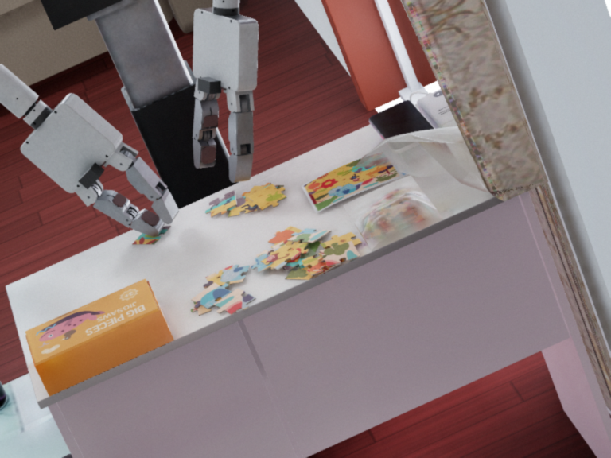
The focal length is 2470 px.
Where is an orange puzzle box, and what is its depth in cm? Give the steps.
Pixel: (125, 331)
Endpoints: (34, 365), (160, 308)
Size in pixels = √((160 - 34)² + (365 - 308)²) = 138 px
Physical size ≈ 22.7 cm
Distance from the camera = focal length · physical size / size in pixels = 2470 · 22.7 / 138 = 406.3 cm
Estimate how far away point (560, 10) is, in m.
3.933
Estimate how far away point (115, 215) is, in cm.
442.6
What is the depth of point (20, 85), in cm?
435.1
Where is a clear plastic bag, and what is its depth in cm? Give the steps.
Pixel: (375, 214)
Endpoints: (357, 228), (427, 196)
Size in pixels = √((427 - 357)² + (228 - 196)²) = 77 px
Physical size ≈ 13.0 cm
Distance from the camera = focal length · physical size / size in pixels = 2470 · 13.0 / 77 = 417.0 cm
